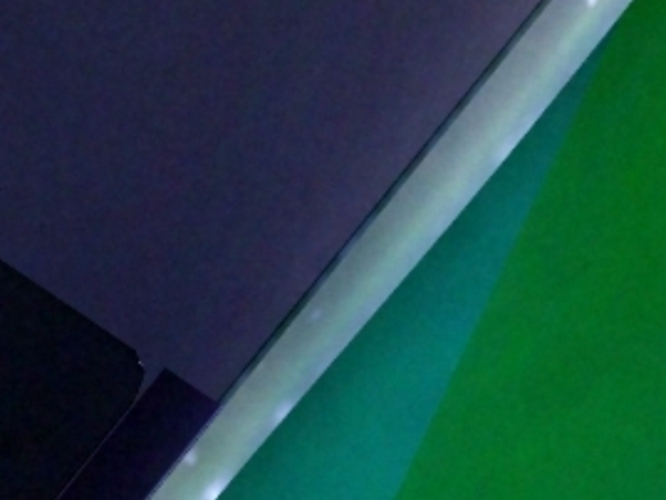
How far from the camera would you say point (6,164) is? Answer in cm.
About 11.3 cm
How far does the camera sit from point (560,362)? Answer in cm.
About 20.4 cm
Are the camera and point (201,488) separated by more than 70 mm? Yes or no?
Yes
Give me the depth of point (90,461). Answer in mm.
About 137 mm
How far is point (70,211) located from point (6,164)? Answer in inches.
About 0.4 in
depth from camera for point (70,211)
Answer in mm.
About 120 mm
